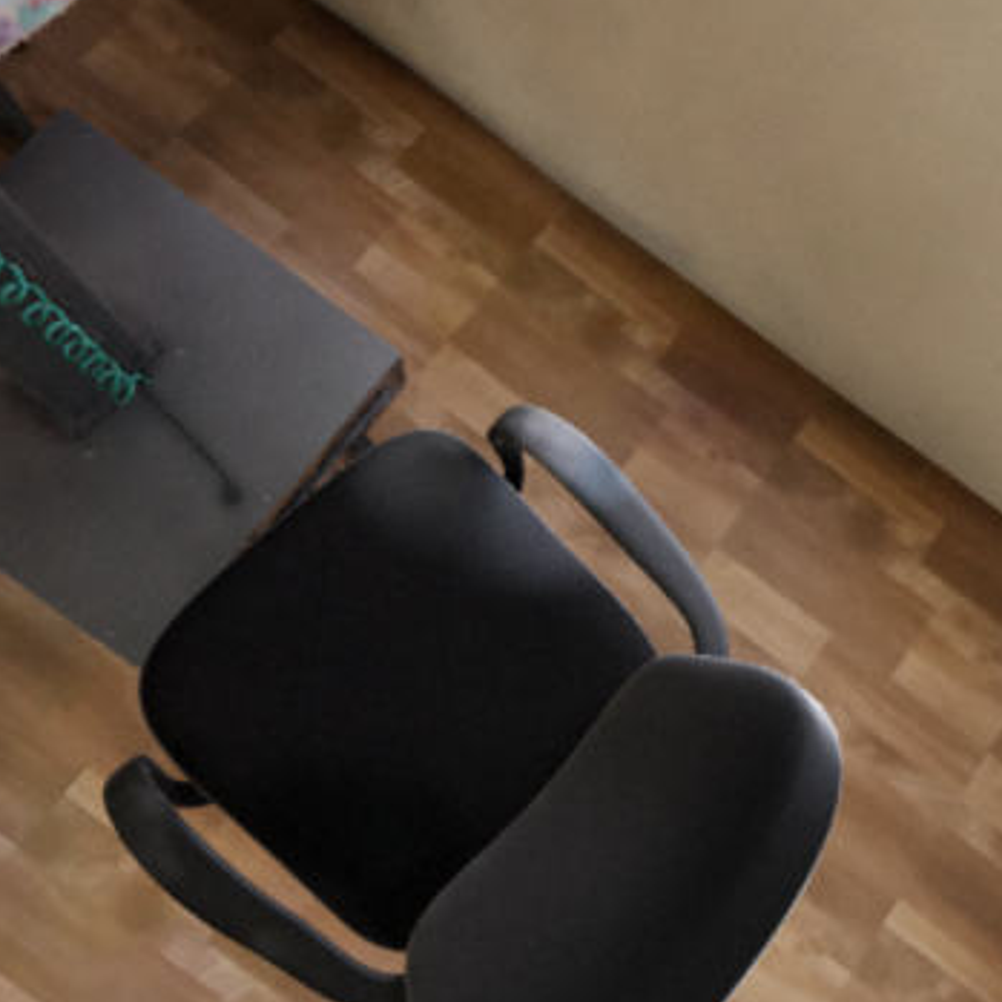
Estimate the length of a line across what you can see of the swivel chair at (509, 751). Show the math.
True size ≈ 60.8 cm
Opposite edges: (287, 974), (696, 565)
Size in pixels = √((696 − 287)² + (974 − 565)²) = 578 px
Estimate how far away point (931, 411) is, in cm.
185.6
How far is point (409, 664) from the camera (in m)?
1.261
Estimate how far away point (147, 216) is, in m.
1.444
